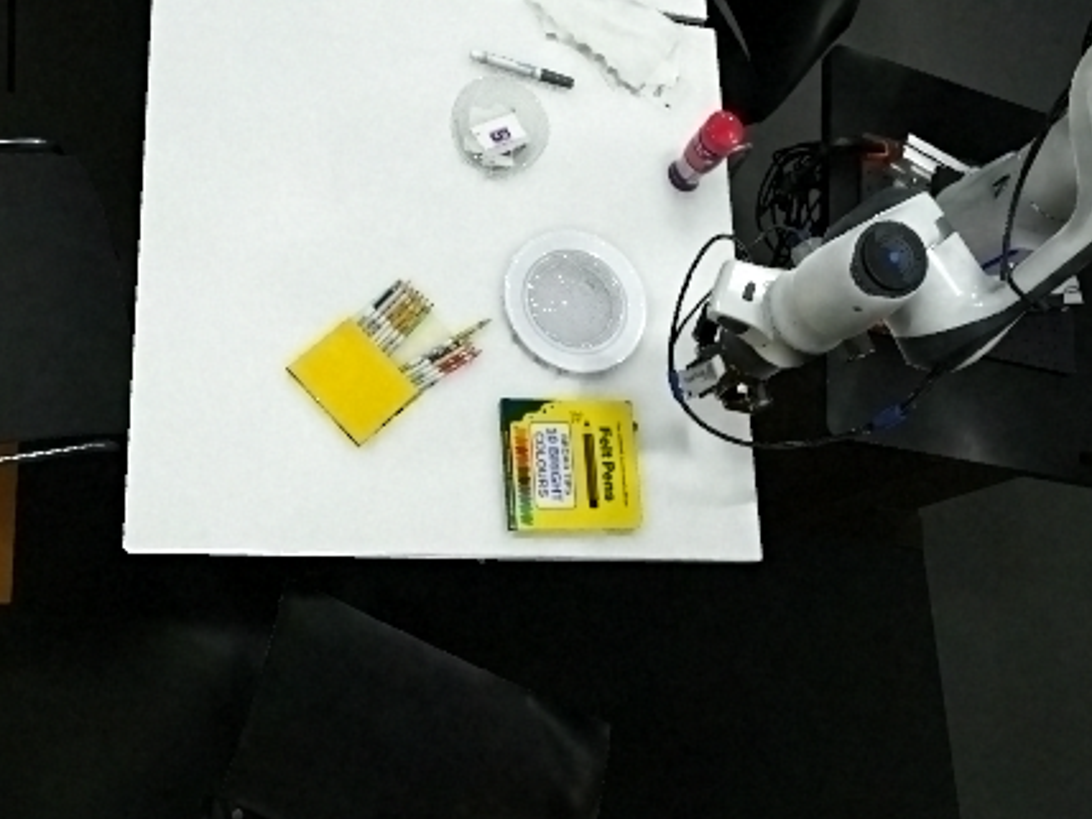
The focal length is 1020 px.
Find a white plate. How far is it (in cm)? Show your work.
Location: (542, 246)
Opposite edges: (542, 234), (609, 369)
Span in pixels = √((609 − 542)² + (369 − 234)²) = 151 px
Actual span ≈ 19.1 cm
Distance from the camera = focal length × actual span ÷ span in pixels = 1020 × 19.1 ÷ 151 = 129.0 cm
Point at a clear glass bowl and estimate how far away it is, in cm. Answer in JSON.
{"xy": [468, 98], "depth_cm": 126.9}
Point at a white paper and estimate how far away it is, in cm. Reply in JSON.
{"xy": [623, 42], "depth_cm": 138.7}
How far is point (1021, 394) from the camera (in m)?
1.443
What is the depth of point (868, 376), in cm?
137.9
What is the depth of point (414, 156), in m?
1.267
